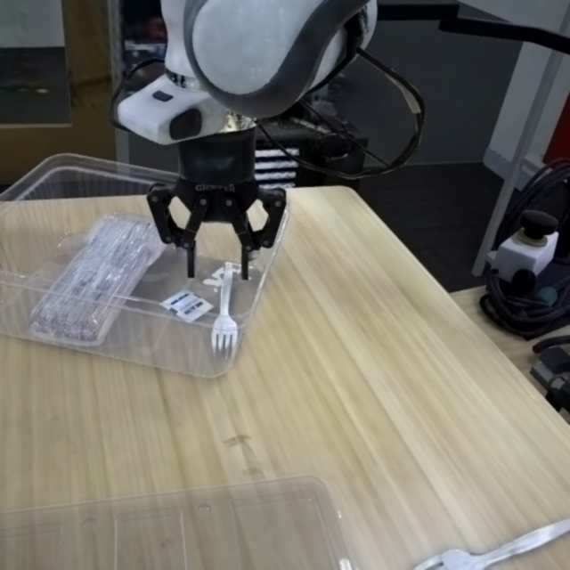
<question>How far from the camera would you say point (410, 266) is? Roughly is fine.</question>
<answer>0.75 m</answer>
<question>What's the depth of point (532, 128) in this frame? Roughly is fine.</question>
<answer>2.11 m</answer>
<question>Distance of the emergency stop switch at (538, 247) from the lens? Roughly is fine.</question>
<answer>0.86 m</answer>
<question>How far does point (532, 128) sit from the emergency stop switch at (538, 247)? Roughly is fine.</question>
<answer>1.44 m</answer>
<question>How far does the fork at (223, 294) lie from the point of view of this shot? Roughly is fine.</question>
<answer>0.64 m</answer>
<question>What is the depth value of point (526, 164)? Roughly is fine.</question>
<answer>2.16 m</answer>
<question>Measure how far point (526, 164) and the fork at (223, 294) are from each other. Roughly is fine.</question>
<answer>1.84 m</answer>
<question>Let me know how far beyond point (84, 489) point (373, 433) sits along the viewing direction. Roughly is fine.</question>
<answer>0.08 m</answer>
